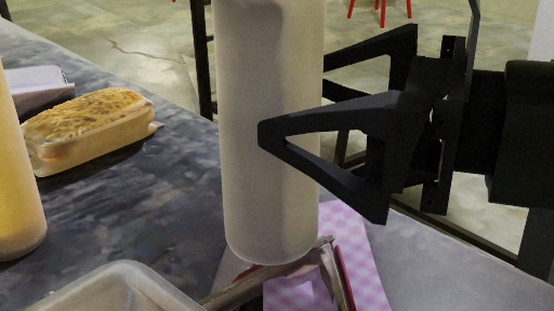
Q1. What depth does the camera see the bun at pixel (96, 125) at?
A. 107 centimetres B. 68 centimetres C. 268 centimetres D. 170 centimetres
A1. B. 68 centimetres

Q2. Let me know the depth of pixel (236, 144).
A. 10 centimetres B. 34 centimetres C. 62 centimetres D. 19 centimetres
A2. B. 34 centimetres

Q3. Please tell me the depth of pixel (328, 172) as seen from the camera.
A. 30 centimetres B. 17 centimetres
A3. A. 30 centimetres

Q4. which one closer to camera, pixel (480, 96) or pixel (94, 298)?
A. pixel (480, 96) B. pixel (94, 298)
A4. A. pixel (480, 96)

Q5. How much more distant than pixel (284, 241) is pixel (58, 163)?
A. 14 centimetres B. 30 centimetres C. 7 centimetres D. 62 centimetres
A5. B. 30 centimetres

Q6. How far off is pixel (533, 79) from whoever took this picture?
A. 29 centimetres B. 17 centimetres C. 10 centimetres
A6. A. 29 centimetres

